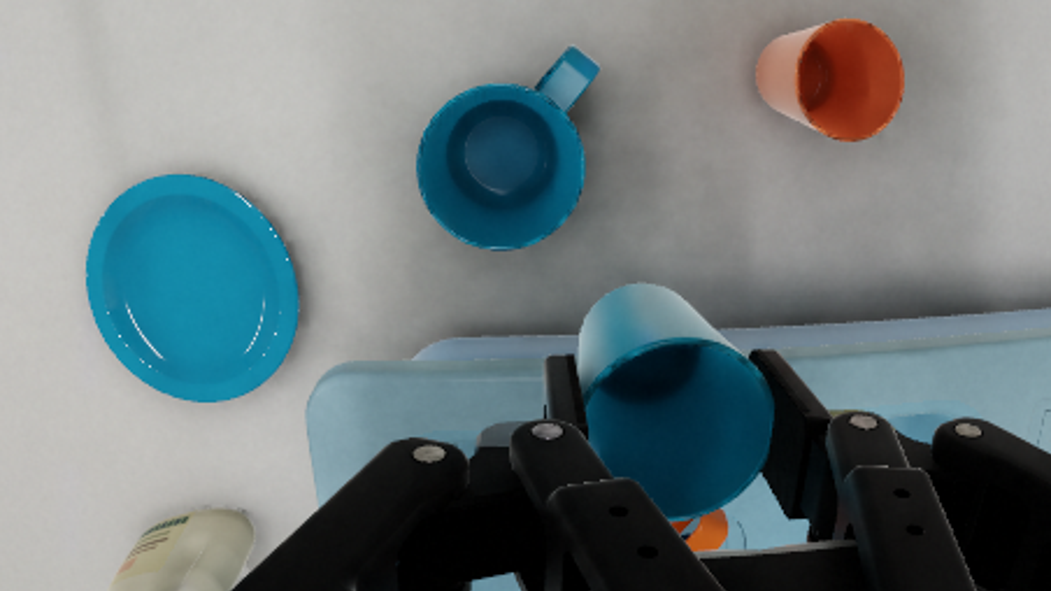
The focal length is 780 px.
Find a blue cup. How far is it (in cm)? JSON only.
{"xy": [498, 133], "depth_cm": 29.1}
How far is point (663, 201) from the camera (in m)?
0.303
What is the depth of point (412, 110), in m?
0.291
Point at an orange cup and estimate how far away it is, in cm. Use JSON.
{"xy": [828, 94], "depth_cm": 28.9}
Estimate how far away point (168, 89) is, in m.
0.284
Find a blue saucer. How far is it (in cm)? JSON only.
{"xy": [217, 338], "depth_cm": 30.4}
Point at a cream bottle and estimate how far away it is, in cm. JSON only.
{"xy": [201, 557], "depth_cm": 28.6}
